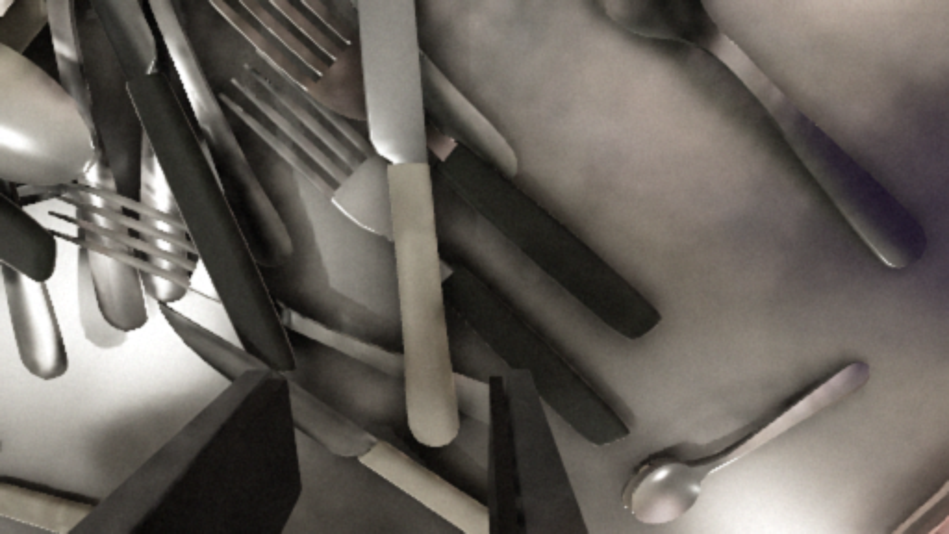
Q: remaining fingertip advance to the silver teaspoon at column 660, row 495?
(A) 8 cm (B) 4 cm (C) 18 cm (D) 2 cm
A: (A)
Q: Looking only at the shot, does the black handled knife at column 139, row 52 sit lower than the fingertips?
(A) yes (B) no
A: (B)
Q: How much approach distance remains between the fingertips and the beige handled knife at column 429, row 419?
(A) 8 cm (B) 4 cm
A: (A)
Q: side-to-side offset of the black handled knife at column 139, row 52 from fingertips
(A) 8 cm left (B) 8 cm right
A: (A)
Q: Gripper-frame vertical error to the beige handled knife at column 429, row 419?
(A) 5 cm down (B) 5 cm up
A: (A)
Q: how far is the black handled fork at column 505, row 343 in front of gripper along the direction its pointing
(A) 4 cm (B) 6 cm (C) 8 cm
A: (C)
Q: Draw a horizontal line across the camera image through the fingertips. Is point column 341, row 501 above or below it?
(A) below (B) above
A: (A)
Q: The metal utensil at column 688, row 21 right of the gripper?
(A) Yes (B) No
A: (A)
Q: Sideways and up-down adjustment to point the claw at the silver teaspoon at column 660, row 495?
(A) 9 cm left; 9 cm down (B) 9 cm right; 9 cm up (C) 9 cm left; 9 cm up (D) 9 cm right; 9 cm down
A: (D)
